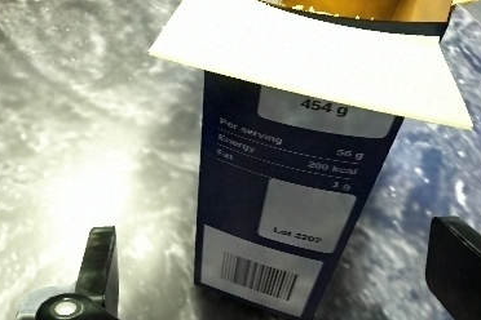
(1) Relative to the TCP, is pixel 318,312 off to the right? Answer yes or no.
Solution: yes
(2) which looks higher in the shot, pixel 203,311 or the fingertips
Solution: the fingertips
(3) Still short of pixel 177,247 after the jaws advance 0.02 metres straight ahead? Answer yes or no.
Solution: yes
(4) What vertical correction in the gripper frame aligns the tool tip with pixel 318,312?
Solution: down: 0.037 metres
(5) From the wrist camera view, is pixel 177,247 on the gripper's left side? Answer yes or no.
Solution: yes
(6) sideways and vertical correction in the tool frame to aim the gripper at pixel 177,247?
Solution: left: 0.024 metres and down: 0.022 metres
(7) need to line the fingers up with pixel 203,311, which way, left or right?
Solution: left
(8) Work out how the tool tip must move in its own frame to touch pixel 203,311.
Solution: left: 0.016 metres, down: 0.036 metres and forward: 0.014 metres
